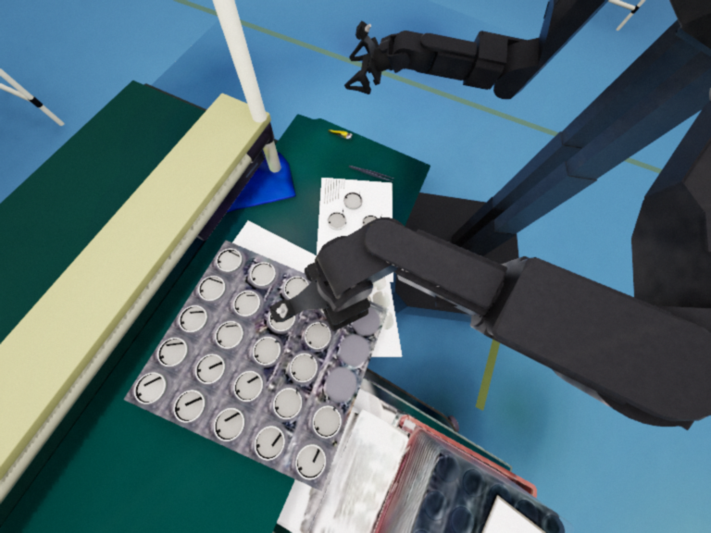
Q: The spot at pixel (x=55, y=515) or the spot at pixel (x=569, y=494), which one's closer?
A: The spot at pixel (x=55, y=515)
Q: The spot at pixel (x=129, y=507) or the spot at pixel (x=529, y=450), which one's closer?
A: The spot at pixel (x=129, y=507)
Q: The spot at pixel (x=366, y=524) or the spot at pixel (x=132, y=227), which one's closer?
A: The spot at pixel (x=132, y=227)
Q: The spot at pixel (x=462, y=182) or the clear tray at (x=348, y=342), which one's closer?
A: The clear tray at (x=348, y=342)
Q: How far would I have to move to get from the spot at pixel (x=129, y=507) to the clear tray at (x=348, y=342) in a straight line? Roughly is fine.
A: Approx. 0.46 metres
